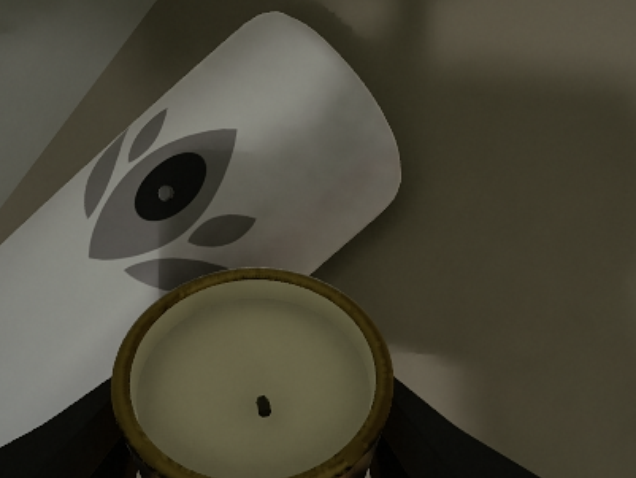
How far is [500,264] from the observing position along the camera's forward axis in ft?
0.560

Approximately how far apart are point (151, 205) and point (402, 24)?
0.112 m

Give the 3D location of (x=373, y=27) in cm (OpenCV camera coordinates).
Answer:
(2.0, -7.7, 18.4)

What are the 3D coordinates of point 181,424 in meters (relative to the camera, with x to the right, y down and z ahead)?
(-0.025, 0.034, 0.089)

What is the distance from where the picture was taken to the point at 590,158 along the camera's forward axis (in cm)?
16.7

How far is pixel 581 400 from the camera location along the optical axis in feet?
0.537

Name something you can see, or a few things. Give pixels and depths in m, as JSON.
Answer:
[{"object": "gold candle", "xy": [229, 413], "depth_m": 0.092}]

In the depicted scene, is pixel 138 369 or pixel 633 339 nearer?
pixel 138 369

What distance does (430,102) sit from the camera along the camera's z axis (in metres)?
0.178

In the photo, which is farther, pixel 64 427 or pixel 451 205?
pixel 451 205

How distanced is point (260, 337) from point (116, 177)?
68 millimetres

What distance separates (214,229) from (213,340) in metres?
0.039

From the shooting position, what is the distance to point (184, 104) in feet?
0.460

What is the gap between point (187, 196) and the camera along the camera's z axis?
0.438 ft

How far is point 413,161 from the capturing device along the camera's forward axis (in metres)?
0.178

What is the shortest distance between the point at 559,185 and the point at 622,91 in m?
0.035

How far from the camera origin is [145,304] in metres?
0.136

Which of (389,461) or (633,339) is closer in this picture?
(389,461)
